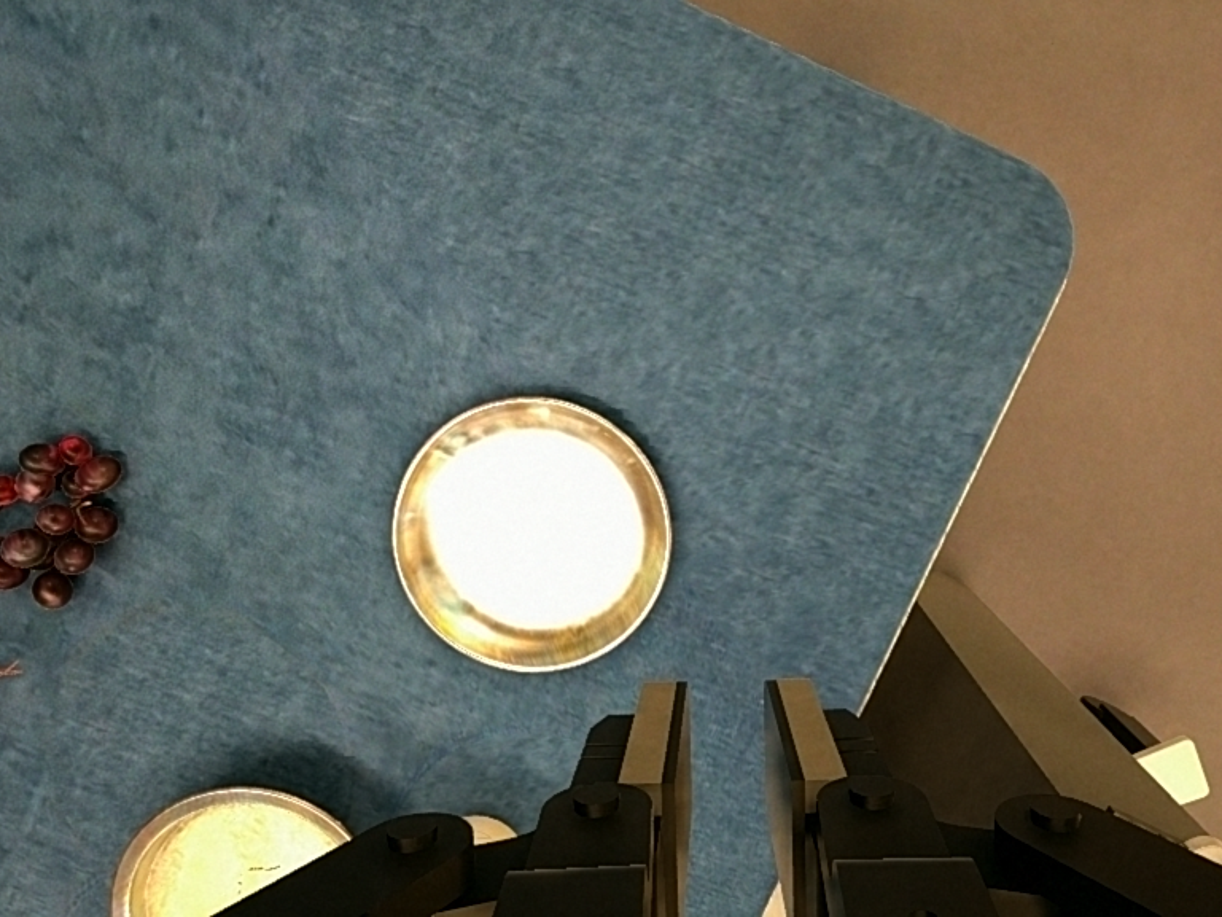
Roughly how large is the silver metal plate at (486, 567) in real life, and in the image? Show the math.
Real span ≈ 13.9 cm
Edge pixels: (391, 534), (671, 534)
Span in pixels = 671 - 391 = 280 px
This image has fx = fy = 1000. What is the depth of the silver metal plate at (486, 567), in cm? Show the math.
Depth = focal length · real span / span in pixels = 1000 · 13.9 / 280 = 49.6 cm
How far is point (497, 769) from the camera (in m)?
0.532
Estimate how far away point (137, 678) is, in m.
0.521
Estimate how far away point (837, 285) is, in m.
0.501
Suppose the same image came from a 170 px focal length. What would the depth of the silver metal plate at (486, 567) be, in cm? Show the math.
Depth = focal length · real span / span in pixels = 170 · 13.9 / 280 = 8.4 cm
